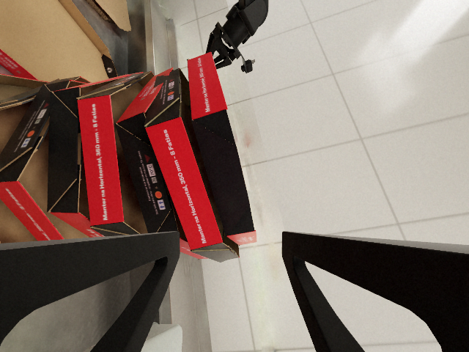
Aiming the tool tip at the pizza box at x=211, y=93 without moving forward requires 2 centimeters left and 13 centimeters up.
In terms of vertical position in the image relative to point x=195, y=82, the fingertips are further down.
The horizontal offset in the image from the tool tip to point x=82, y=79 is 27 centimeters left.
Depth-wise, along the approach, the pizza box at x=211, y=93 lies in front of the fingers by 9 centimeters.
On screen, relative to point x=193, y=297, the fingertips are higher.
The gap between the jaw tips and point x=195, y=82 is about 20 centimeters.
